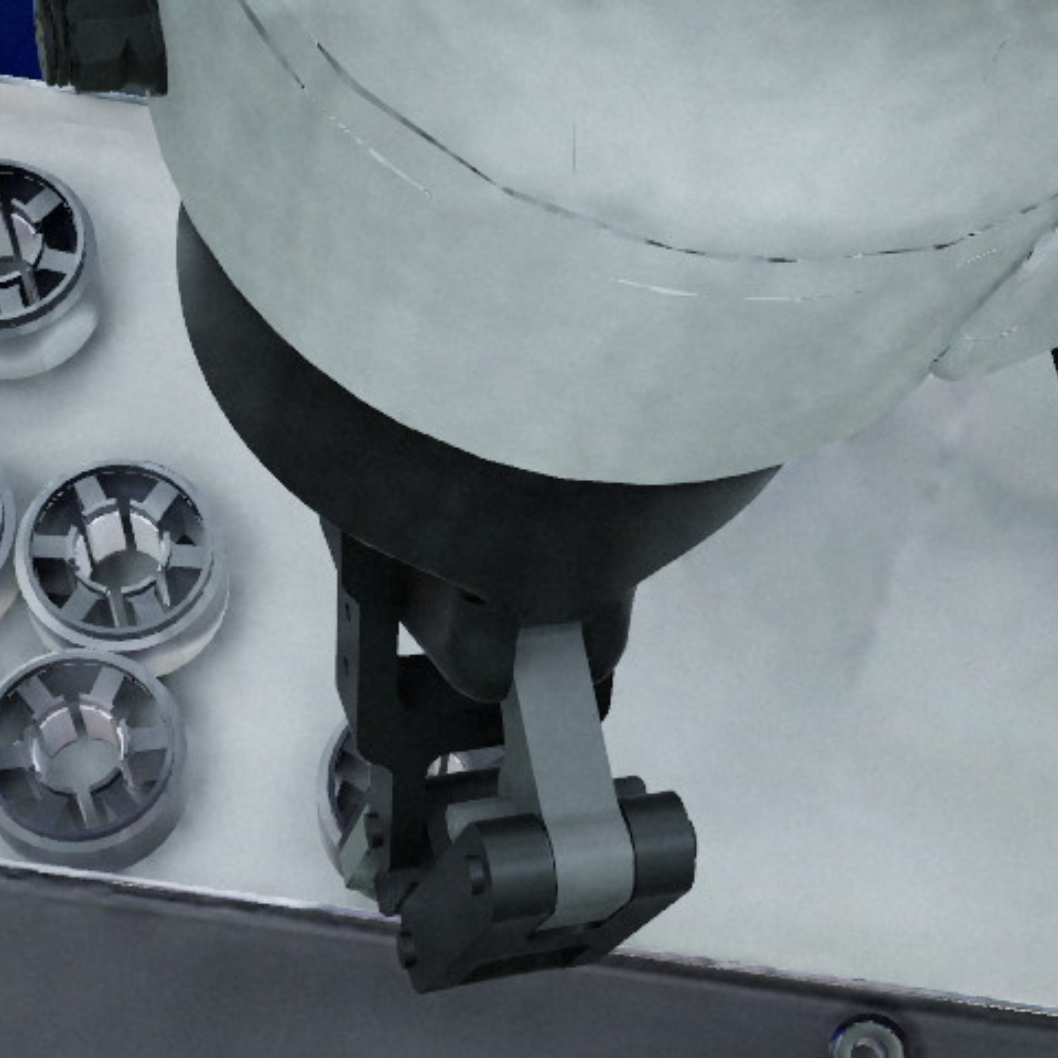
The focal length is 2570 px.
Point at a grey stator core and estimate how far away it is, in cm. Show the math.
Pixel: (67, 571)
Edge pixels: (18, 536), (228, 586)
Apparent size = √((228 - 18)² + (586 - 536)²) = 216 px
Actual size ≈ 3.7 cm
Depth = focal length · actual size / apparent size = 2570 · 3.7 / 216 = 44.0 cm
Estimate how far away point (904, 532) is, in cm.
48.2
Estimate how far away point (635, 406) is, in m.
0.218
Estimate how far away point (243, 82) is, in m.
0.204
